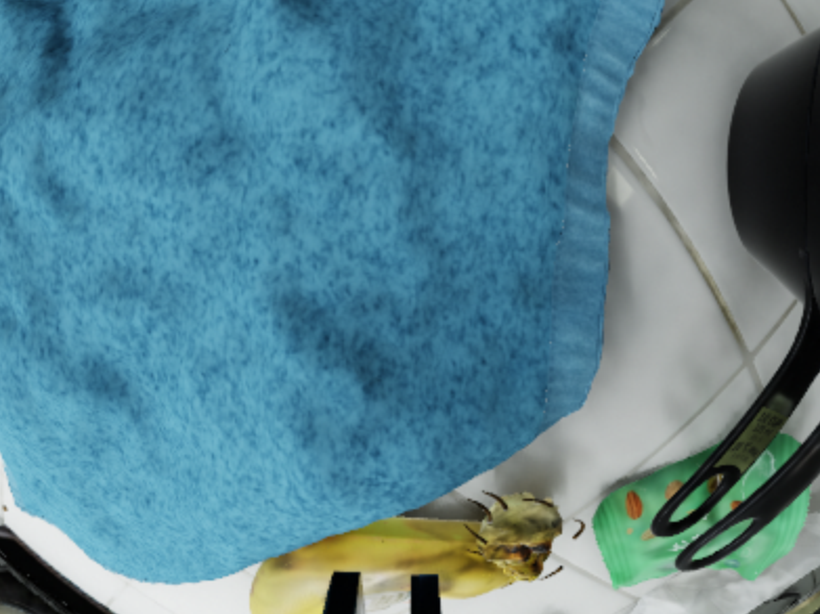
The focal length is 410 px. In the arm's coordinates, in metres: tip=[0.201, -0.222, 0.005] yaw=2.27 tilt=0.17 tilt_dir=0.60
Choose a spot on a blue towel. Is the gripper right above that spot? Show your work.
Blue towel: pixel (166, 135)
Spot straight below the gripper: (394, 504)
Gap right in the picture ≈ -0.055 m
Gap up in the picture ≈ 0.114 m
Picture right, in the arm's axes = (cos(yaw), sin(yaw)) = (cos(2.27), sin(2.27)) = (-0.644, 0.765)
Picture up, in the arm's axes = (-sin(yaw), cos(yaw)) = (-0.765, -0.644)
Move = gap right × picture right + gap up × picture up = -0.055 × (-0.644, 0.765) + 0.114 × (-0.765, -0.644) = (-0.052, -0.115) m
New position = tip + move = (0.201, -0.222) + (-0.052, -0.115) = (0.149, -0.337) m
Length of the move = √((-0.052)² + (-0.115)²) = 0.126 m
Lined up (within 0.02 m)? 0.126 ≥ 0.02, so no
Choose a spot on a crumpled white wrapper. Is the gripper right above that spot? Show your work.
Crumpled white wrapper: pixel (714, 591)
Spot straight below the gripper: (394, 504)
Gap right in the picture ≈ 0.178 m
Gap up in the picture ≈ -0.097 m
Picture right, in the arm's axes = (cos(yaw), sin(yaw)) = (cos(2.27), sin(2.27)) = (-0.644, 0.765)
Picture up, in the arm's axes = (-sin(yaw), cos(yaw)) = (-0.765, -0.644)
Move = gap right × picture right + gap up × picture up = 0.178 × (-0.644, 0.765) + (-0.097) × (-0.765, -0.644) = (-0.040, 0.199) m
New position = tip + move = (0.201, -0.222) + (-0.040, 0.199) = (0.161, -0.023) m
Length of the move = √((-0.040)² + 0.199²) = 0.203 m
Lined up (within 0.02 m)? 0.203 ≥ 0.02, so no
